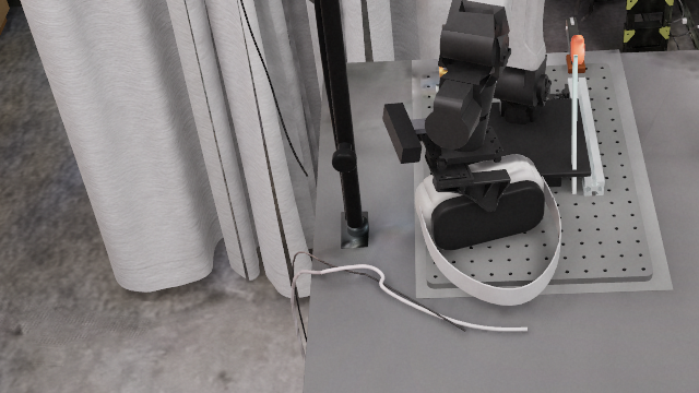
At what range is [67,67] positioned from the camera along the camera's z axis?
2422mm

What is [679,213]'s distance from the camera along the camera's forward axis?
1.623 meters

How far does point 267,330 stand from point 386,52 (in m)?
0.845

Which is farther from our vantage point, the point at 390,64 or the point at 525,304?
the point at 390,64

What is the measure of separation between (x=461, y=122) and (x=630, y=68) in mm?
604

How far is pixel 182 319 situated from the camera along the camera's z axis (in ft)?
9.397

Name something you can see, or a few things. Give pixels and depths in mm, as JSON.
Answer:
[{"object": "headset", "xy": [524, 211], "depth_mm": 1571}]

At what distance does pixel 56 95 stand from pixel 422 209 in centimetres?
123.4

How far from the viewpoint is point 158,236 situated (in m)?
2.795

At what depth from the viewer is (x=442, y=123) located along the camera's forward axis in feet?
4.511

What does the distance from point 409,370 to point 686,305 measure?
0.378 metres

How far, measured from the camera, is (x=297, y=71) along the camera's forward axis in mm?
2567

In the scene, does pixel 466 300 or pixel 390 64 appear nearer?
pixel 466 300

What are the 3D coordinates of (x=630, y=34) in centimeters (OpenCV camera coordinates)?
(80.9, -46.6, 328.6)

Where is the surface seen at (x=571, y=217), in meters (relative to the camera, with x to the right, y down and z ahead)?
(0.315, 0.030, 1.618)

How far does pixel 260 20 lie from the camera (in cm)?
243.3

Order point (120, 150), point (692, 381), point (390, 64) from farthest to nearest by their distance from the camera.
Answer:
point (120, 150) > point (390, 64) > point (692, 381)

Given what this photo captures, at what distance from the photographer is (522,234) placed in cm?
160.4
